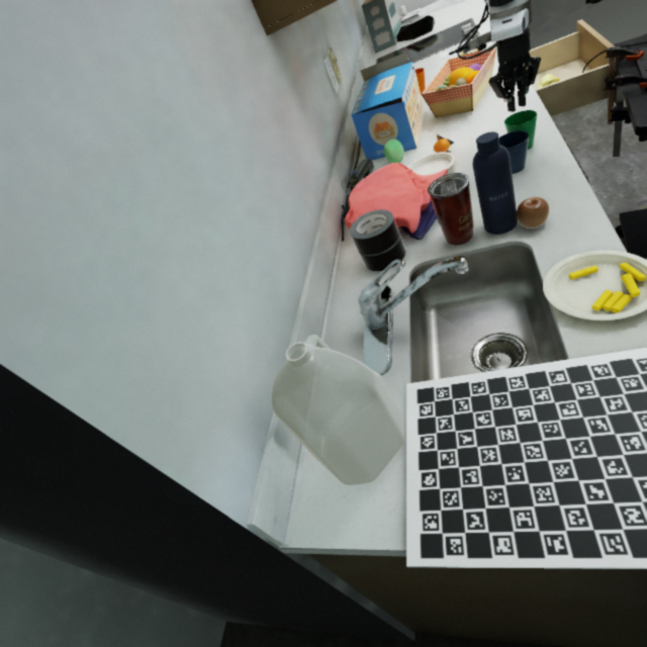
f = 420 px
[request] Estimate the distance that separates the black tape roll at pixel [370, 228] and the dark blue bottle at pixel [486, 168]. Use centimeters.
[reply] 31.6cm.
[request] Tell me the depth offset from the dark blue bottle at pixel [486, 168] to the black tape roll at pixel [370, 228]. Use centimeters.
[reply] 22.3cm.
[request] Between the white plastic jug at pixel [354, 409] and the blue toy food box at pixel [385, 106], what's the distance? Use centimeters.
[reply] 112.6cm.
[request] Looking at this photo, what's the depth of the spot at pixel [569, 356]? Use centimeters.
[reply] 69.8cm.
[request] Between the blue toy food box at pixel [385, 106] and the white plate at pixel [556, 281], which is further from where the shot was taken?
[reply] The blue toy food box.
